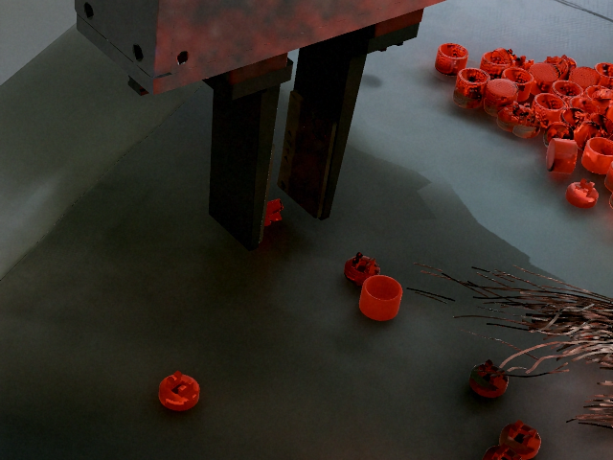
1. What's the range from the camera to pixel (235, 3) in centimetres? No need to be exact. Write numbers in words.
thirty-seven centimetres
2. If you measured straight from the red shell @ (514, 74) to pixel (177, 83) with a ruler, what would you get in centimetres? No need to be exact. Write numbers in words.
twenty-five centimetres
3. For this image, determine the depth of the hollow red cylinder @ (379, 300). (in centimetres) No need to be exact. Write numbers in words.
forty-five centimetres
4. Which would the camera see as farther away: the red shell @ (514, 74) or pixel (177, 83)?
the red shell @ (514, 74)
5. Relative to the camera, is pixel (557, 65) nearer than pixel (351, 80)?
no
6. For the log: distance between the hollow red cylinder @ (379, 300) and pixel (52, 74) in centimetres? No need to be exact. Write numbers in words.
nineteen centimetres
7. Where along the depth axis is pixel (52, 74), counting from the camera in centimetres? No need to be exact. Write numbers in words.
fifty-five centimetres
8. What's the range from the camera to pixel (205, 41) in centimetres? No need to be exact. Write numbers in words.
thirty-seven centimetres
